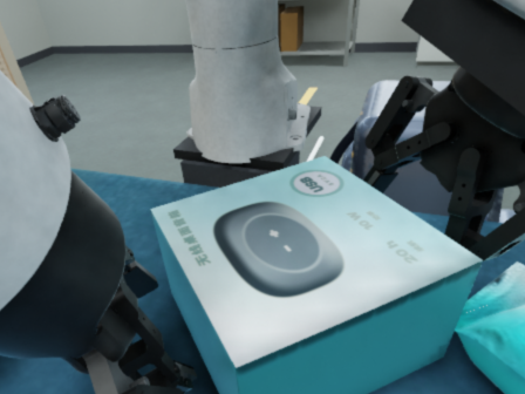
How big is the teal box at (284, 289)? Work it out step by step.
True size ≈ 17.6 cm
Endpoints: (191, 334), (427, 222)
Apparent size = sqrt((427 - 191)^2 + (334 - 222)^2) = 261 px
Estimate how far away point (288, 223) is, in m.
0.273
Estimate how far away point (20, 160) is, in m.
0.097
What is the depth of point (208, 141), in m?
0.542
